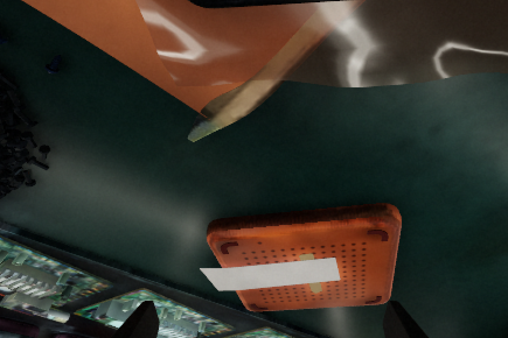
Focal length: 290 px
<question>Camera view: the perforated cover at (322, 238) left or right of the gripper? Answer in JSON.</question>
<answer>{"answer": "right"}</answer>
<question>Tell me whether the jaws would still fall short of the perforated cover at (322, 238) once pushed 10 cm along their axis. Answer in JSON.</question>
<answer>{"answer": false}</answer>
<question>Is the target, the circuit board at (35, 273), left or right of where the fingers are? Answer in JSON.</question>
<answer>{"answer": "left"}</answer>
